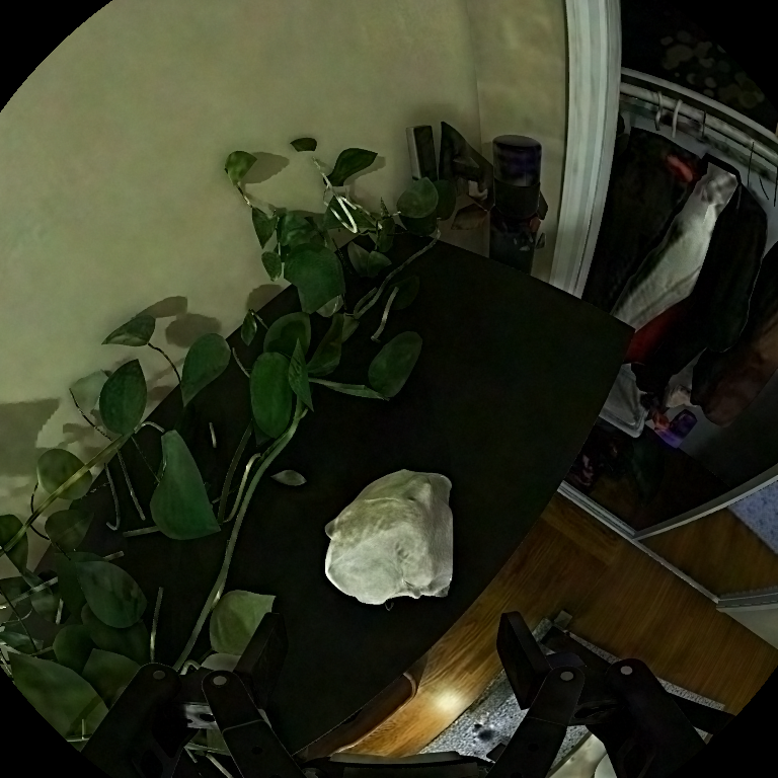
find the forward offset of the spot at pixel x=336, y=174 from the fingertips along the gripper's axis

Roughly 0.232 meters

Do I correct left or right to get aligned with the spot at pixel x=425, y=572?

Right

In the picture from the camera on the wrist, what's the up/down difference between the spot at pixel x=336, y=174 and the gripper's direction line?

Up 0.372 meters

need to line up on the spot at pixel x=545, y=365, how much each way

Right 0.141 meters / up 0.121 meters

